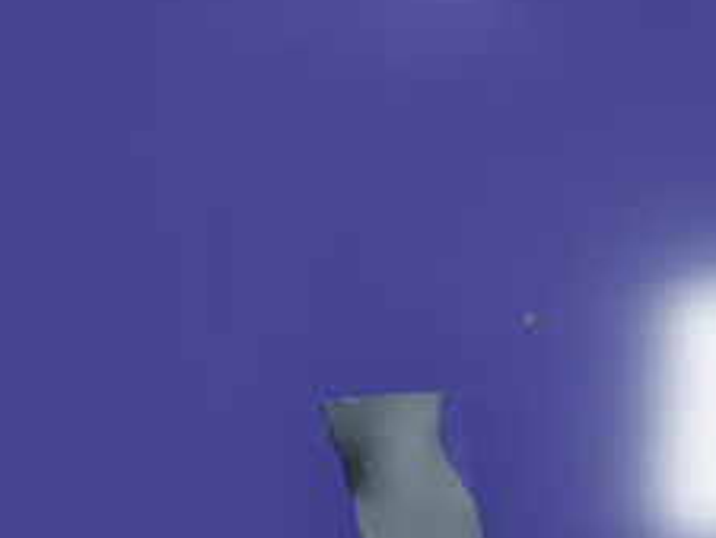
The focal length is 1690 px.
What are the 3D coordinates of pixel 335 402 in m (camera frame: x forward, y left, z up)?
(0.142, 0.002, -0.011)

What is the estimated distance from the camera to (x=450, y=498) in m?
0.144

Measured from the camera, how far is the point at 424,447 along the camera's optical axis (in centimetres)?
14.3

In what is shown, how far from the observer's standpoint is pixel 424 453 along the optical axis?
14.3 centimetres

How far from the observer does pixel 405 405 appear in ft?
0.472

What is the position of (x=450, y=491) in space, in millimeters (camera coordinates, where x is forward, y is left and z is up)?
(144, -8, -19)

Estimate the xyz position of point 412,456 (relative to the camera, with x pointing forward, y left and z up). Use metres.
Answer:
(0.143, -0.005, -0.016)

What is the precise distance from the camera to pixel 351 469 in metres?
0.143

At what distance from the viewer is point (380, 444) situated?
5.66 inches

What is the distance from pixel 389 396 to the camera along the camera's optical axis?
143 mm

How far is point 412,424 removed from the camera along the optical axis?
0.471 ft

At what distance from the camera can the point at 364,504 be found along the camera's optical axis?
143mm
